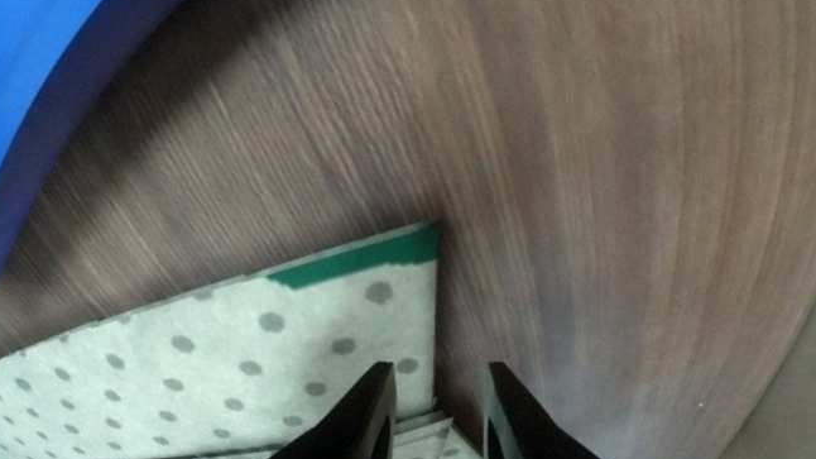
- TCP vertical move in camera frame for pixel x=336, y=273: up
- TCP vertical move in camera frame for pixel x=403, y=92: up
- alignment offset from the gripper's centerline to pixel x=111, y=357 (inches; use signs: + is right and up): [-4.8, -0.4]
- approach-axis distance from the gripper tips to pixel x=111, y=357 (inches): 0.4
